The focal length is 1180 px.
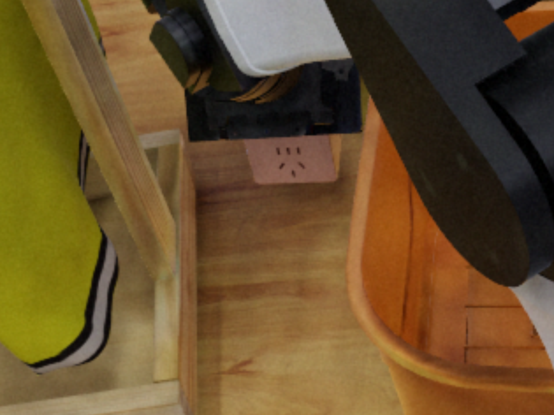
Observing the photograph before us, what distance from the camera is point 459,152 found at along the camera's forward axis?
33.3 centimetres

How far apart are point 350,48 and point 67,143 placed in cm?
38.1

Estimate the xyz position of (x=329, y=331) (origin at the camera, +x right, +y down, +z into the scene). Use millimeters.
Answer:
(35, 83, 785)

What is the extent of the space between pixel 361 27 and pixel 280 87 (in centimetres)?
34.0

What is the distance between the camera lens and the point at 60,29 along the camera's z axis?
615mm

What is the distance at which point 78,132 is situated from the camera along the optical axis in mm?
735

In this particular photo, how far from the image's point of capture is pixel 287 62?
50.2 cm

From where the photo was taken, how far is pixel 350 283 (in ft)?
1.94

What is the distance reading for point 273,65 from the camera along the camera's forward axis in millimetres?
514

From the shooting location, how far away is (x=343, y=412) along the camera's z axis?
74.2 centimetres

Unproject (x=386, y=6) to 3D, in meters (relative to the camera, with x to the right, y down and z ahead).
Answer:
(0.031, -0.057, 0.331)

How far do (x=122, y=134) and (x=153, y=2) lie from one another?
0.321 ft

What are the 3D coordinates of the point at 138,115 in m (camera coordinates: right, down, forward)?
(-0.113, -0.075, 0.963)

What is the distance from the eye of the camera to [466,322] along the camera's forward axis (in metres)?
0.77

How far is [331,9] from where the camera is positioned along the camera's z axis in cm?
36.2
